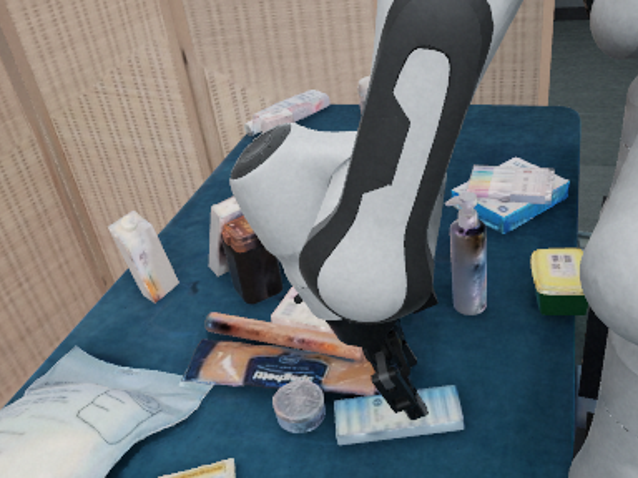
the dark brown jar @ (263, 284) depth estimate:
95.6 cm.
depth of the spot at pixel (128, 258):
96.5 cm.
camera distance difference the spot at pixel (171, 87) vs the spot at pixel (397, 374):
139.8 cm.
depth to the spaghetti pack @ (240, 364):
83.9 cm.
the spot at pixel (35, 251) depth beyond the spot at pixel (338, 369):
95.6 cm.
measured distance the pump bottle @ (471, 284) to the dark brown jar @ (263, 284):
30.1 cm.
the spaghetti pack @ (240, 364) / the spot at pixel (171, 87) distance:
139.0 cm.
